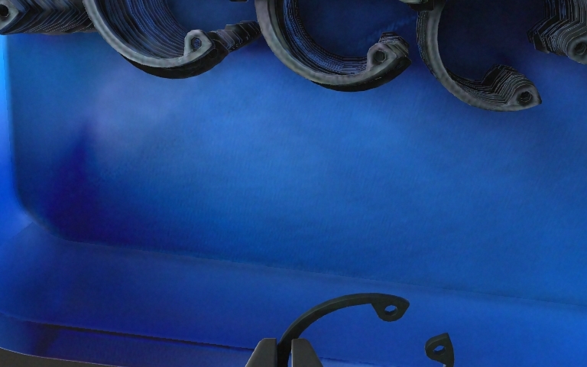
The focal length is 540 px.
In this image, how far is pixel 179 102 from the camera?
161mm

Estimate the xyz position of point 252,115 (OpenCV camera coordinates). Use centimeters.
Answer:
(-1.2, -2.1, 16.2)

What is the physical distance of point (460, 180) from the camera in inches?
6.76

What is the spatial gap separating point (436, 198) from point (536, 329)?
0.058 metres

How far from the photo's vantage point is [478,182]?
0.565ft

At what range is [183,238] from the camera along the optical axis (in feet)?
0.593

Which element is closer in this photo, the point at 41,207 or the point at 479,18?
the point at 479,18

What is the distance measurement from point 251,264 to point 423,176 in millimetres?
65

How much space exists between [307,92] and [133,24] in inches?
2.10

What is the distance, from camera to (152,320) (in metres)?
0.165

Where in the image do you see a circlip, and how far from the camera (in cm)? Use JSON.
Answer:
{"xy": [294, 332], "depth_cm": 10.4}

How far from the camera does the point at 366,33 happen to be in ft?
0.500

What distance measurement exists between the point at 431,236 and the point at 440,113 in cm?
4.3

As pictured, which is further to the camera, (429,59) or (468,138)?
(468,138)

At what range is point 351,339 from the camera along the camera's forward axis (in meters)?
0.170

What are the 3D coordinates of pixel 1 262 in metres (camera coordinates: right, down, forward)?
(-0.089, 0.024, 0.165)

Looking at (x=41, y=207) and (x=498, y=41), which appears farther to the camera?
(x=41, y=207)

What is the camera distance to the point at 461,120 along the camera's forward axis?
6.43 inches
